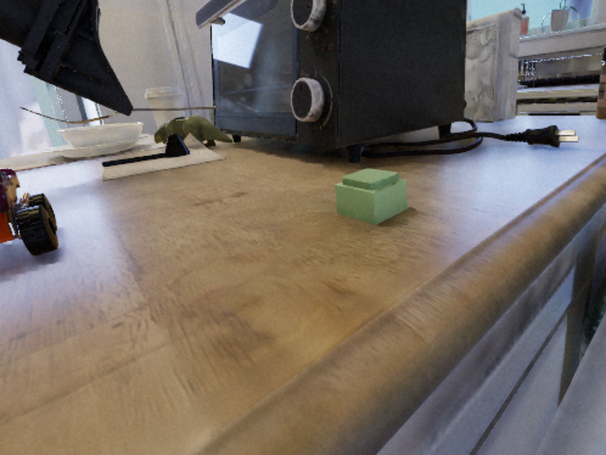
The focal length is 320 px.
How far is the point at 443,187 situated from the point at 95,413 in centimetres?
22.1

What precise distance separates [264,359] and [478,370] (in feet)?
0.537

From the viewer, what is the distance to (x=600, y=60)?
1.155 metres

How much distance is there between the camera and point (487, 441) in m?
0.245

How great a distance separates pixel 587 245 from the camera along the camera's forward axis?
336mm

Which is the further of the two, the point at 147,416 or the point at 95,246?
the point at 95,246

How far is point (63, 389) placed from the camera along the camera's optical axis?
0.351ft

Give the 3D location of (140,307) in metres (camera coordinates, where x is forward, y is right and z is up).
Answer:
(0.141, -0.063, -0.029)

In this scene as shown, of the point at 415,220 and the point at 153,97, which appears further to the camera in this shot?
the point at 153,97

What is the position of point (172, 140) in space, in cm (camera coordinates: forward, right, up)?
(47.9, -19.0, 13.5)

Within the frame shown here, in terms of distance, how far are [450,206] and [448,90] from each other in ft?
0.847

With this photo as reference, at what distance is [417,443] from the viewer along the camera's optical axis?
0.175 m

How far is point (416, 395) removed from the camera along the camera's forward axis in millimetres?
101

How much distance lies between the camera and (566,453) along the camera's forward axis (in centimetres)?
15.8

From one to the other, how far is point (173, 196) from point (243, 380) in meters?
0.226

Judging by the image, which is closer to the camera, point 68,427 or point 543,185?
point 68,427

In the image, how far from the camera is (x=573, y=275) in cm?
32.2
